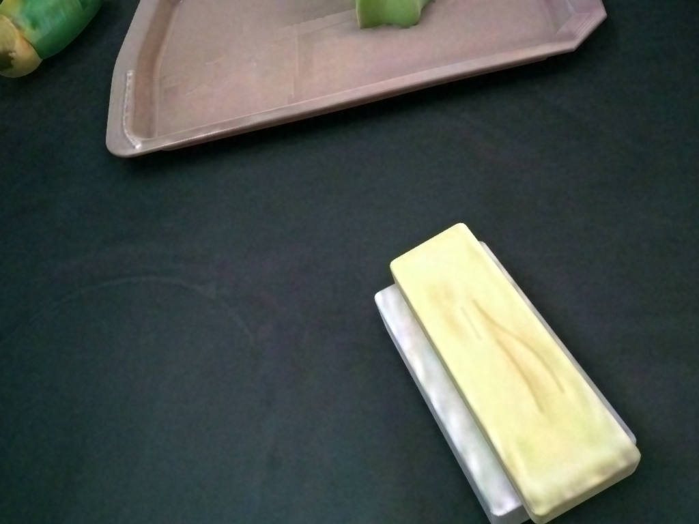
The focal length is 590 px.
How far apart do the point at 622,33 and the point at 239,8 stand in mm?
190

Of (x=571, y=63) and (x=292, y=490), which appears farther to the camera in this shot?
(x=571, y=63)

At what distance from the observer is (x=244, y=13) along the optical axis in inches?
12.20

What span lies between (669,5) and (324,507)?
0.235m

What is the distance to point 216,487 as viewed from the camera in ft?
0.558

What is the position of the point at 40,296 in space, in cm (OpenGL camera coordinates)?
(-12.2, -1.4, -23.2)

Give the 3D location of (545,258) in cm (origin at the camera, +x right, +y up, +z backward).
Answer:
(6.3, 0.1, -18.7)

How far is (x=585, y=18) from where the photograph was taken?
22.9cm

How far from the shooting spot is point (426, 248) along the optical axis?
162 mm

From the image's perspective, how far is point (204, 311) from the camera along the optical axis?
0.208m

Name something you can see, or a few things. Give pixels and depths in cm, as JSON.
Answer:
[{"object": "yellow-topped rectangular block", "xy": [522, 381], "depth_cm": 13.4}]

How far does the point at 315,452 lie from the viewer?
169mm

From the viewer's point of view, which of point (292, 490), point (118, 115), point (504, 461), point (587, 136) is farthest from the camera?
point (118, 115)

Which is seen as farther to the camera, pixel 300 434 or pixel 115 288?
pixel 115 288

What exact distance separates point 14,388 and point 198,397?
73 millimetres

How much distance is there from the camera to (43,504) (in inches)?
7.10

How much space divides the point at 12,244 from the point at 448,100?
0.642ft

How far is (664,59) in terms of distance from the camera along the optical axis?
0.224 metres
